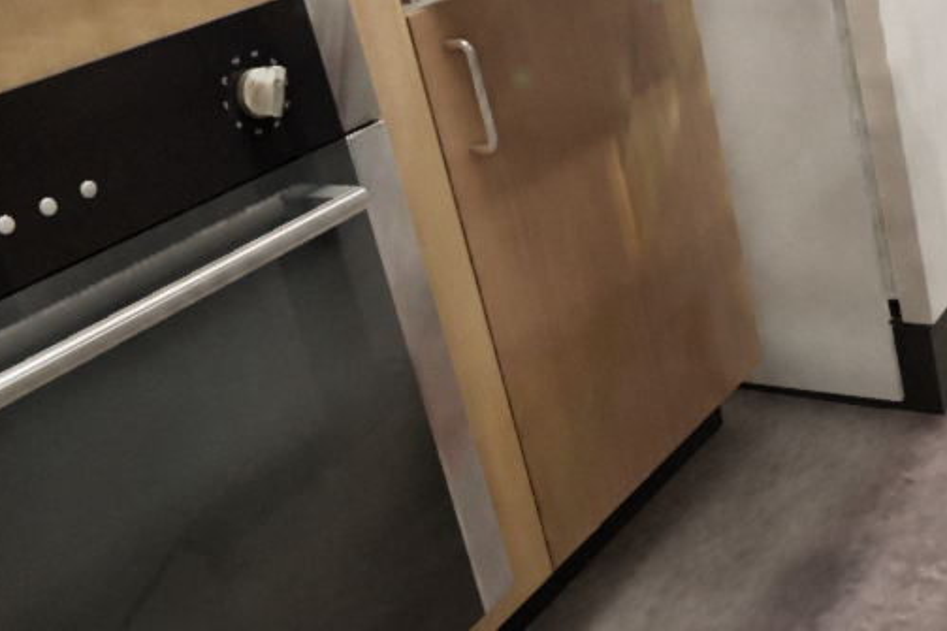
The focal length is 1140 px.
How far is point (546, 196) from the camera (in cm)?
114.8
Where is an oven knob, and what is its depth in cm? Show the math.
Pixel: (256, 87)
Endpoints: (261, 68), (261, 118)
Size in the image = 118 - 68 = 50 px
True size ≈ 3.7 cm
Distance = focal length × true size / size in the image = 1140 × 3.7 / 50 = 84.4 cm
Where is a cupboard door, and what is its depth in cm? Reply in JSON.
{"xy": [661, 328], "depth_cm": 129.9}
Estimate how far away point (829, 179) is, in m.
1.402
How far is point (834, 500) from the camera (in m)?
1.333
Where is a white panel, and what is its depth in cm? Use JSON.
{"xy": [946, 206], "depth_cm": 141.5}
